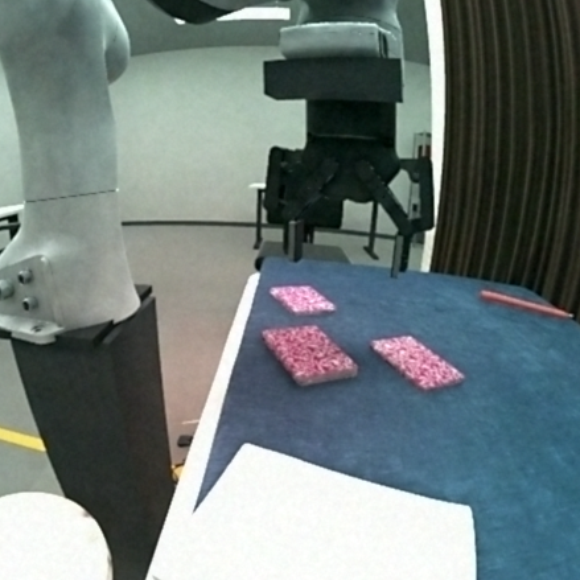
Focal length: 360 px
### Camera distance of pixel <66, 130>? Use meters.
That's 0.275 m.

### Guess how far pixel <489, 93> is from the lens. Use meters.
It's 0.681 m away.

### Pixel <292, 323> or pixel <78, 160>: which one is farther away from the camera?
Pixel <292, 323> is deeper.

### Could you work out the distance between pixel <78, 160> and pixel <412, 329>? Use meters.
They're about 0.406 m apart.

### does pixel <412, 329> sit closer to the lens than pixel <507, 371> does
no

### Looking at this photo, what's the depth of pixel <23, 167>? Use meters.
The camera is 0.284 m from pixel <23, 167>.

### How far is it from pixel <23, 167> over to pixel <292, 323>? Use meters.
Looks like 0.338 m.

